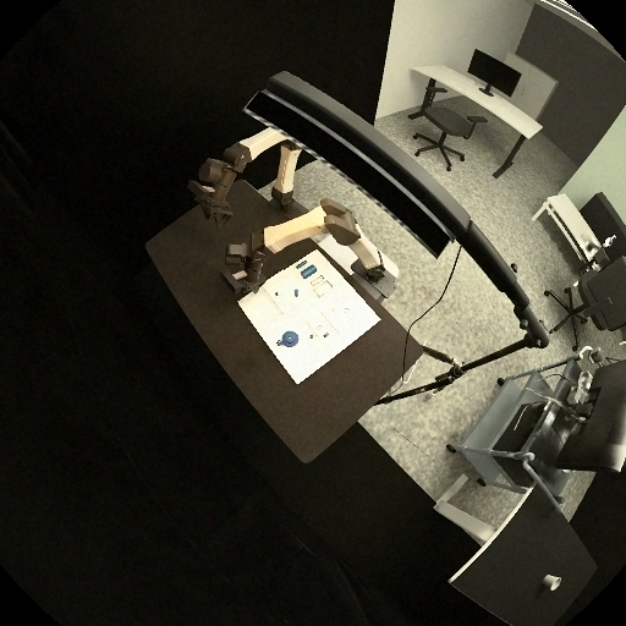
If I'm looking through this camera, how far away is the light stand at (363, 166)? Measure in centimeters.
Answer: 34.4
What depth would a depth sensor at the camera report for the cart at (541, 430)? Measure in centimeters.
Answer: 85.0
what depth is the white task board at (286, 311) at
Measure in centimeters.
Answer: 100.0
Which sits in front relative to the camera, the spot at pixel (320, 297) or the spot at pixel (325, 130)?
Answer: spot at pixel (325, 130)
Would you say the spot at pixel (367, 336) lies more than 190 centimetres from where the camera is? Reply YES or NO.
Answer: NO
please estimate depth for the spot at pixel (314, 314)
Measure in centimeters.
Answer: 100.1
